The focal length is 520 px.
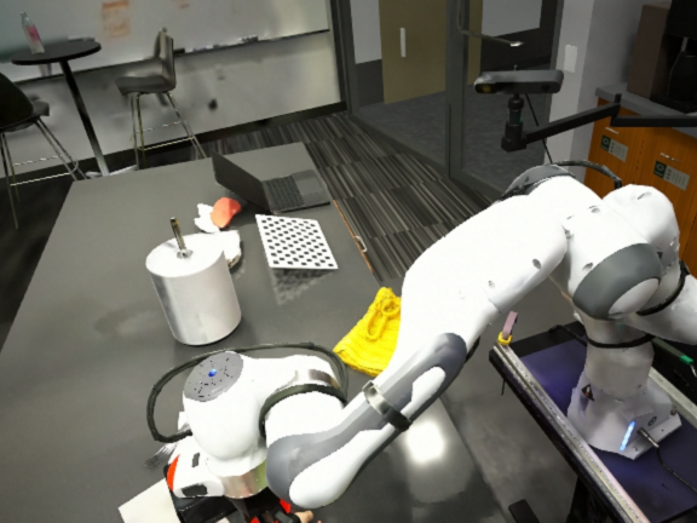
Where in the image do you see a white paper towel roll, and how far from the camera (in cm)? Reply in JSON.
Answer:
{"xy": [215, 310], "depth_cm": 123.3}

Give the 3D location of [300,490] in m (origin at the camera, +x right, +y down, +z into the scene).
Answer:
(-0.048, 0.231, 0.527)

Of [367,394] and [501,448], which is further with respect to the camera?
[501,448]

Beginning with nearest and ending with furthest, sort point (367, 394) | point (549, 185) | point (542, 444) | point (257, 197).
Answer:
point (367, 394) → point (549, 185) → point (257, 197) → point (542, 444)

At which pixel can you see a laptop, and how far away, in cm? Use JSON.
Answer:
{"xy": [312, 190], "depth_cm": 189.8}

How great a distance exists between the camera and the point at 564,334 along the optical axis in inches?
51.53

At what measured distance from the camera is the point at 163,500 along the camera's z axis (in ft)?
3.109

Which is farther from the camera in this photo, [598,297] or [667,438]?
[667,438]

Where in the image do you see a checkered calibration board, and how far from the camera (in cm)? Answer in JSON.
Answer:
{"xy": [291, 240], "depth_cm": 156.9}

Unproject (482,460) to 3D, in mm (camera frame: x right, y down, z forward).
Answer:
(510, 759, 1952)

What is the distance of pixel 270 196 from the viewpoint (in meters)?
1.890

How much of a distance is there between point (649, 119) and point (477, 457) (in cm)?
134.7

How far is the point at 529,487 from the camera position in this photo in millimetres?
1843

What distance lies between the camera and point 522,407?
2134mm

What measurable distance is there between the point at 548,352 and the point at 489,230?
814mm

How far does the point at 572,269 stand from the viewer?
575 millimetres

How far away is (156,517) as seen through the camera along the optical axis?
3.025ft

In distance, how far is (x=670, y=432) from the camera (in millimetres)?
1005

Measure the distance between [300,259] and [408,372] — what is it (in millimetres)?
991

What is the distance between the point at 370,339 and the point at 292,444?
2.218 feet
